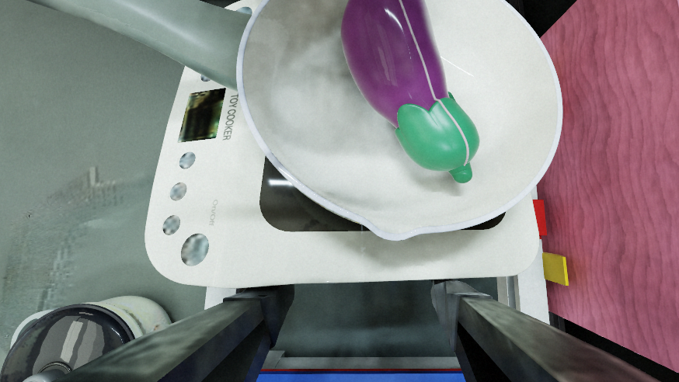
Q: How far across, left or right, is the cream round container at (133, 308) from the jaws in cm? Round it. Digits only. Use signs: + is right.
A: -24
Q: As seen by the hand camera, should the hand move up or down to line up on the cream round container at (133, 308)?
A: down
Q: How far in front of the tool tip does the cream round container at (133, 308) sit along the approach axis, ignoring sideways offset in cm? Round it. Digits only.
A: 10
